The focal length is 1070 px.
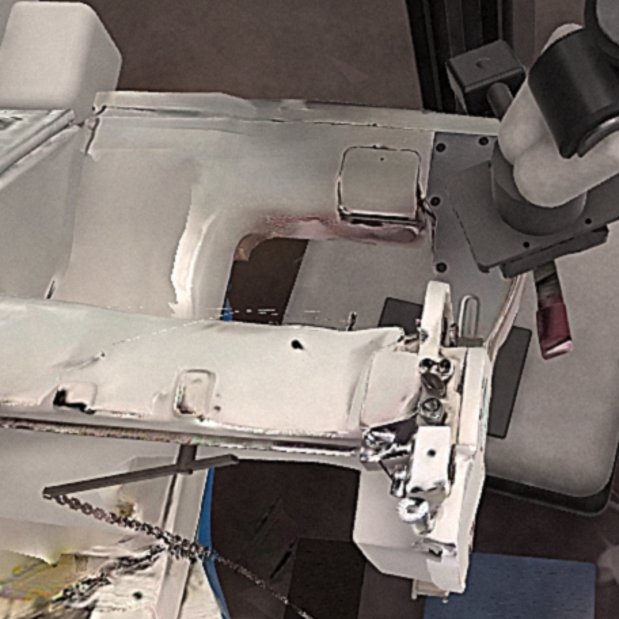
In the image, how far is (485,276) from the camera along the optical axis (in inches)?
31.95

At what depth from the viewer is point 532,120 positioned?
0.575m

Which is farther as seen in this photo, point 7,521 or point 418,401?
point 7,521

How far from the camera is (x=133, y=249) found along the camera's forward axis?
34.17 inches

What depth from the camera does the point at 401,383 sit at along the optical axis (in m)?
0.556

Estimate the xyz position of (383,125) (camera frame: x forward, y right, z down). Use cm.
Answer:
(87.6, 6.1, -15.0)

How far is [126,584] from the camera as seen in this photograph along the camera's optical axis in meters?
0.762

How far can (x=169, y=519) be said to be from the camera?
0.776 meters

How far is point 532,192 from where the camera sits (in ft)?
1.904

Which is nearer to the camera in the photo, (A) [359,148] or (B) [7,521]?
(B) [7,521]

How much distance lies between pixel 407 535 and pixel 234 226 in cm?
41.0

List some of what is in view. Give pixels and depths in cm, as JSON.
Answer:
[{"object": "white sewing machine", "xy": [59, 230], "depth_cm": 85.8}, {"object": "square cover plate", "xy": [367, 177], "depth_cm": 86.4}]

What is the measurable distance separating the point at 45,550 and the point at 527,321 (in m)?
0.777

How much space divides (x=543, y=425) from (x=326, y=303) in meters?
0.332

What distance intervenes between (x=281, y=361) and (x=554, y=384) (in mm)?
828

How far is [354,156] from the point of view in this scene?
86.9cm

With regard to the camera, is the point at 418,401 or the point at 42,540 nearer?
the point at 418,401

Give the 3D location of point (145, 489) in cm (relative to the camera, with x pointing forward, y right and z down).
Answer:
(75.0, -11.1, 12.3)
